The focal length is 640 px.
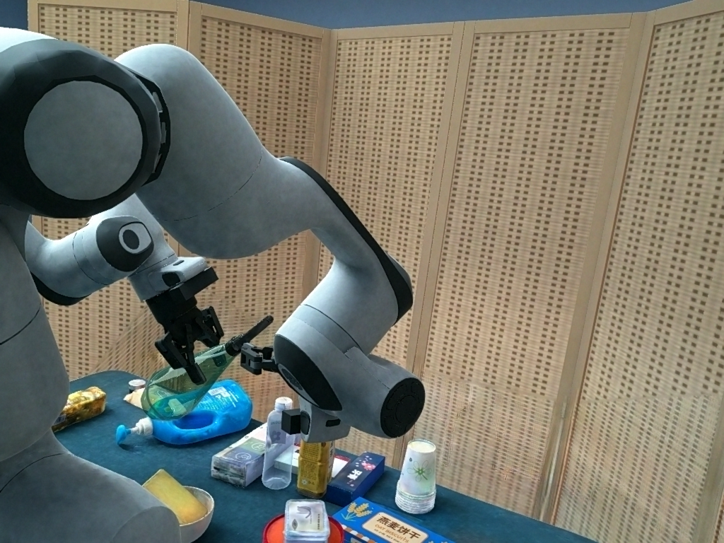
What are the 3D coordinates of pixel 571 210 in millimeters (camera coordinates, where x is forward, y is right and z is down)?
(1580, 521, -152)

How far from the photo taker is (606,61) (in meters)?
1.504

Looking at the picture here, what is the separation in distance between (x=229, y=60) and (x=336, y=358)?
1478 millimetres

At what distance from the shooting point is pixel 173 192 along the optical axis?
482 millimetres

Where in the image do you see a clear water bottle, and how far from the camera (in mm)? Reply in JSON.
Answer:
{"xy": [285, 444], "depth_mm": 1208}

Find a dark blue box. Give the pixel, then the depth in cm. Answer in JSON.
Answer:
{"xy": [349, 480], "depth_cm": 121.5}

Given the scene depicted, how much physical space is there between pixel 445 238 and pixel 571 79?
1.756 feet

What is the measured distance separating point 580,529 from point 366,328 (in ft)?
3.788

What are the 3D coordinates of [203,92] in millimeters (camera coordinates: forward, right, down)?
(467, -116, -131)

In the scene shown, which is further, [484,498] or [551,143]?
[484,498]

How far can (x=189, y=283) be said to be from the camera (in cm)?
103.2

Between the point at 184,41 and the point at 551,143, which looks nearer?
the point at 551,143

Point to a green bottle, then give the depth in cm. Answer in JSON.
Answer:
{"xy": [158, 398], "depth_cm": 113.1}

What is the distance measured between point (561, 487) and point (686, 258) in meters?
0.688

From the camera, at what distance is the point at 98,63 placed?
1.176 ft

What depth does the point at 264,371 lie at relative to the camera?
2201mm

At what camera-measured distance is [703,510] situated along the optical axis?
1207 millimetres

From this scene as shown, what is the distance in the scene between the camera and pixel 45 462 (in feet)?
1.675

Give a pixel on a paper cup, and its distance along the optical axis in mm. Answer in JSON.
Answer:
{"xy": [411, 483], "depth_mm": 1182}

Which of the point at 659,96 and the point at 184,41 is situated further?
the point at 184,41

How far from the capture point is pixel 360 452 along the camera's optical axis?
2106 millimetres
